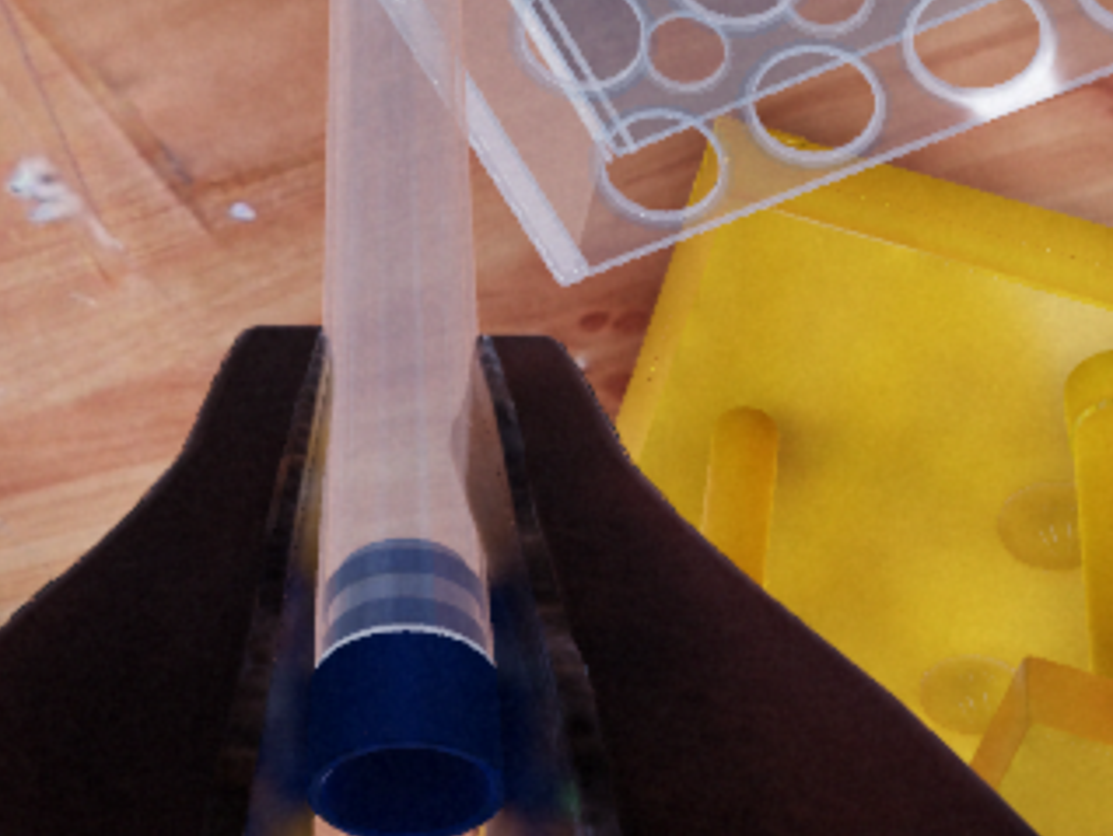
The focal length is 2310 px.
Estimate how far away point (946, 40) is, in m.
0.28
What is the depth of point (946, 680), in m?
0.33
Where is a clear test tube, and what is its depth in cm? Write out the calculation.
Location: (418, 131)
Edge pixels: (322, 293), (476, 293)
Apparent span = 476 - 322 = 154 px
Physical span ~ 1.1 cm
Depth = focal length * physical span / apparent span = 2310 * 1.1 / 154 = 16.5 cm
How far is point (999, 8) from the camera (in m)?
0.28
